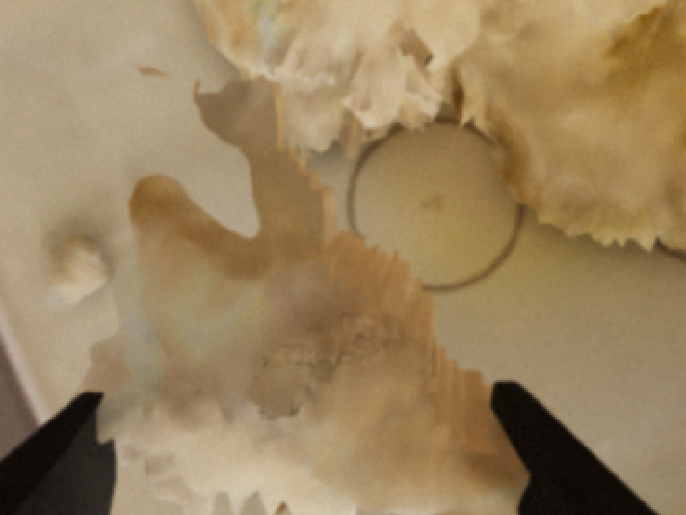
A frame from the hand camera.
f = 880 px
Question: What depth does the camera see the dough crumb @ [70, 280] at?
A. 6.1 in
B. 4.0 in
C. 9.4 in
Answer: C.

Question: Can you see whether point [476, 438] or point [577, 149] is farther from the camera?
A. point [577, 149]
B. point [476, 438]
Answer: A.

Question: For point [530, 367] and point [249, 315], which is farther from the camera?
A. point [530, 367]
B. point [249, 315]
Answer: A.

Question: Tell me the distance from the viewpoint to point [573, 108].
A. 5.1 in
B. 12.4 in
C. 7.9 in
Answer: C.

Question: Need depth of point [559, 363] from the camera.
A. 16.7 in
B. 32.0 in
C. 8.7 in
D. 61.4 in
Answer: C.

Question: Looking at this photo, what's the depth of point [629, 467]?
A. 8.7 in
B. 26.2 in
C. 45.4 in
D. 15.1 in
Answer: A.

